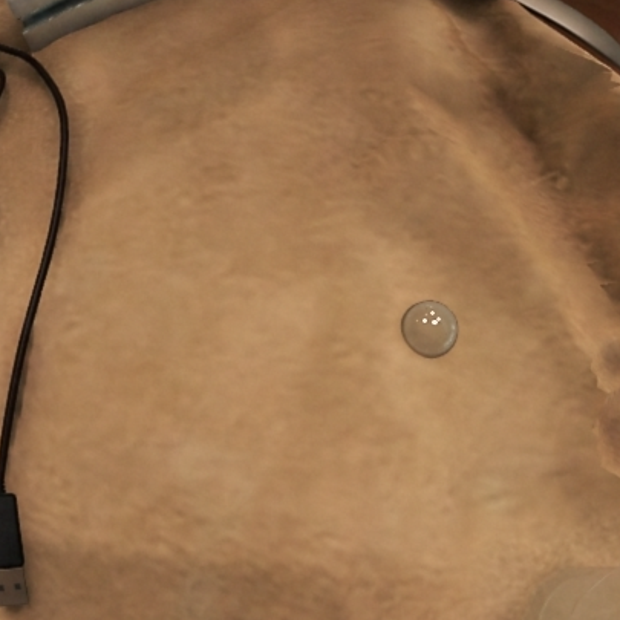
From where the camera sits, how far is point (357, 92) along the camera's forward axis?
0.162m

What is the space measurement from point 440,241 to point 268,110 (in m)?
0.076

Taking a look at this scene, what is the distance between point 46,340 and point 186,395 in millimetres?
55

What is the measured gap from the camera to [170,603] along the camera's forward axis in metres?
0.122

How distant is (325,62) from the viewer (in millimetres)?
166

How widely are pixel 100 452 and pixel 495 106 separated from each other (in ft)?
0.593

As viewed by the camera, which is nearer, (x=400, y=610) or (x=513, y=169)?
(x=400, y=610)

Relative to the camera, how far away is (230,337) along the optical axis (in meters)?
0.147

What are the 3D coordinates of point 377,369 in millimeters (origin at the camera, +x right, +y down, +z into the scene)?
(20, 17, 140)

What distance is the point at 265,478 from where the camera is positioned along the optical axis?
0.135m

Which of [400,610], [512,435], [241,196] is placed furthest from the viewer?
[241,196]

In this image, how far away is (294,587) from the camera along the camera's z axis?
12.2cm

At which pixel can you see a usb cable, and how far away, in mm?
[8,547], 123 mm

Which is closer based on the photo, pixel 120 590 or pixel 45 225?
pixel 120 590

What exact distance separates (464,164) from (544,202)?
0.038 meters

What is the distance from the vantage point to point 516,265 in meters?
0.148

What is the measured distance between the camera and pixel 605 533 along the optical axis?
0.413ft

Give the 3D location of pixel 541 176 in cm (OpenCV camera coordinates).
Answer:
(8.4, -5.4, 16.7)

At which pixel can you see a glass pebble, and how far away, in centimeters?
(427, 325), 14.0 centimeters
